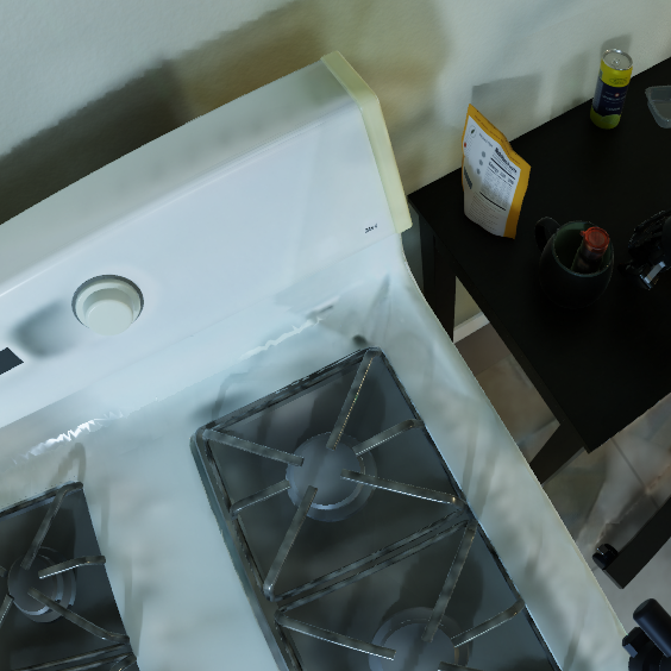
distance camera the clear plastic container near 664,112
I need it in m.
Answer:
0.900m
How much greater is the camera distance to the yellow can near 618,71 than to the surface at 217,180 in m?
Answer:
0.351m
Please report the distance between the lens and the surface at 23,472. I need it in m.
Answer:
0.633m
